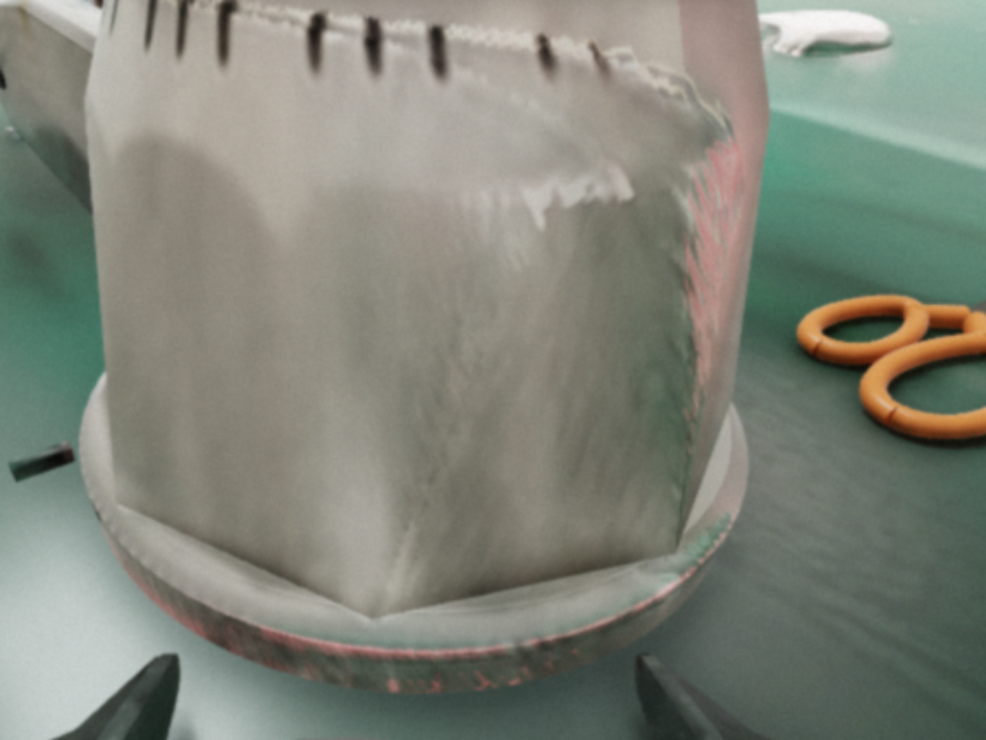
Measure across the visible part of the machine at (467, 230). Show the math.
Physical size: about 12.2 cm
Edge pixels: (72, 193), (750, 258)
Size in pixels = sqrt((750 - 72)^2 + (258 - 193)^2) = 681 px
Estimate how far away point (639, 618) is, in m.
0.15
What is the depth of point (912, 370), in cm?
25.8
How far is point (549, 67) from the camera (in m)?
0.10
